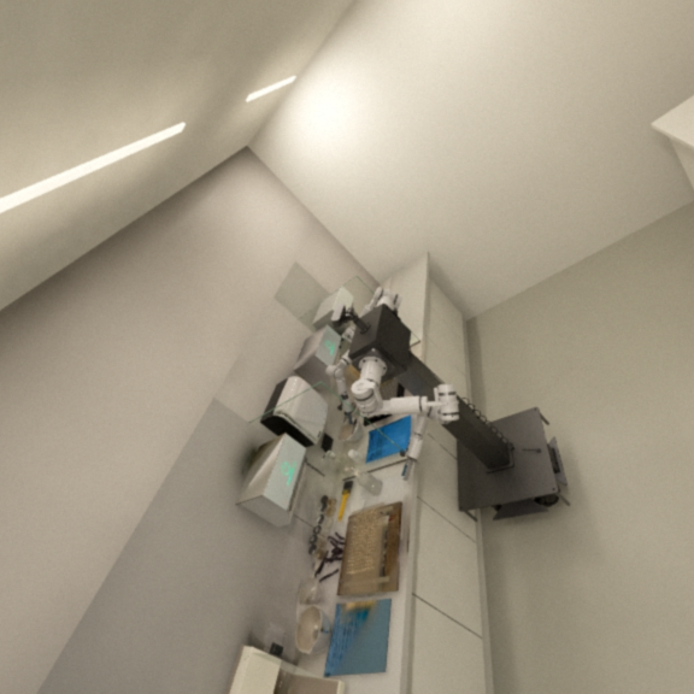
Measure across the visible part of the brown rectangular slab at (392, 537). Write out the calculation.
Actual size ≈ 37.0 cm
Endpoints: (390, 591), (394, 502)
Apparent size = √((394 − 390)² + (591 − 502)²) = 89 px
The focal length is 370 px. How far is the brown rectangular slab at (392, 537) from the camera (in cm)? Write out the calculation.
Depth = focal length × actual size ÷ apparent size = 370 × 37.0 ÷ 89 = 153.8 cm
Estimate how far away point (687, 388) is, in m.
2.036
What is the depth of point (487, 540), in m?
2.292
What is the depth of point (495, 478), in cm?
218.7
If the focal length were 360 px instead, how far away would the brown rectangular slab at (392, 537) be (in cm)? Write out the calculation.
Depth = focal length × actual size ÷ apparent size = 360 × 37.0 ÷ 89 = 149.7 cm
